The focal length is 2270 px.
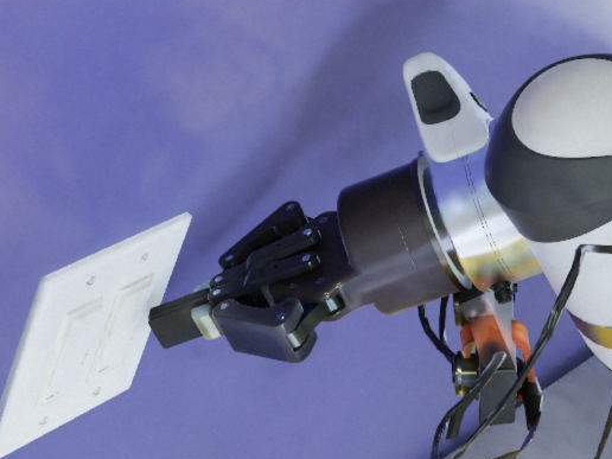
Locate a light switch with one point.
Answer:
(81, 339)

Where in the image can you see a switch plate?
(122,274)

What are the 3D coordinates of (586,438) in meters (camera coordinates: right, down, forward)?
(0.254, 0.189, 2.048)

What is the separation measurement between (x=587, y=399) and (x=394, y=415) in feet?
1.144

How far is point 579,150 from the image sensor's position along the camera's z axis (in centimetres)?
103.8

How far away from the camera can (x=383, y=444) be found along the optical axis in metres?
1.829

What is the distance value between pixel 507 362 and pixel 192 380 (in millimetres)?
276

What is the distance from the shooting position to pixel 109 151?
115.8 cm

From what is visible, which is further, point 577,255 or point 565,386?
point 565,386

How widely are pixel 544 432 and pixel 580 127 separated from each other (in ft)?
3.360

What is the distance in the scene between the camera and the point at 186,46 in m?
1.163

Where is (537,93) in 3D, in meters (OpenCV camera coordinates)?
(0.109, -0.064, 1.065)

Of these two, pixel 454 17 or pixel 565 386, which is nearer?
pixel 454 17

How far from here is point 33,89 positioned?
41.79 inches

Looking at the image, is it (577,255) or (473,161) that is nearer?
(577,255)

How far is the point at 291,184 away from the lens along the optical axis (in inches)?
54.09

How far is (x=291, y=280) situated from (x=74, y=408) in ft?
0.503

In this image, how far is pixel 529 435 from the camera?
122.1cm

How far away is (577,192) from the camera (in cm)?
103.7
